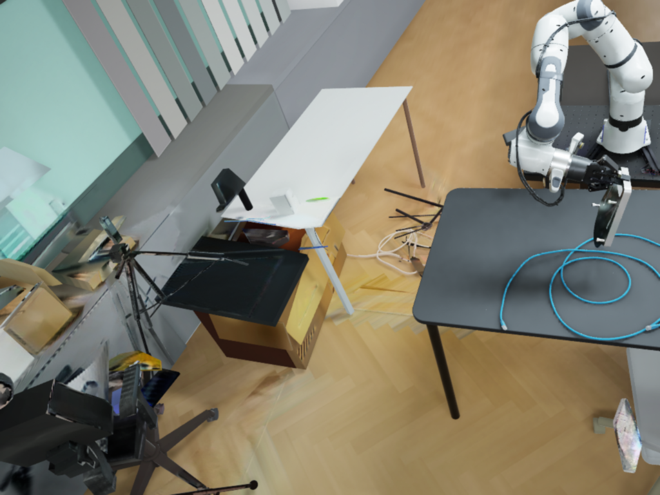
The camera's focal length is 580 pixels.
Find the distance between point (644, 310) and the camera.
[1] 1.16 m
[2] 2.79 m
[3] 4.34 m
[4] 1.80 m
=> 4
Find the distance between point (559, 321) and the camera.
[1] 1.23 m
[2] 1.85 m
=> 2
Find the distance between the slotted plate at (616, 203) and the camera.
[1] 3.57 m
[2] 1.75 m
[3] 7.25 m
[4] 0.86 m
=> 2
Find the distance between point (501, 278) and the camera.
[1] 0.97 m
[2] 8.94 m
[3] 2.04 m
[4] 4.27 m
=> 3
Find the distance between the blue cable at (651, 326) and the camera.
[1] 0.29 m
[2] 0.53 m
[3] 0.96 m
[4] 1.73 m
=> 4
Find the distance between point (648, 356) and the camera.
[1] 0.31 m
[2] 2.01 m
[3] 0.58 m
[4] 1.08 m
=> 2
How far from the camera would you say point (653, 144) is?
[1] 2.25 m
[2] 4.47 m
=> 1
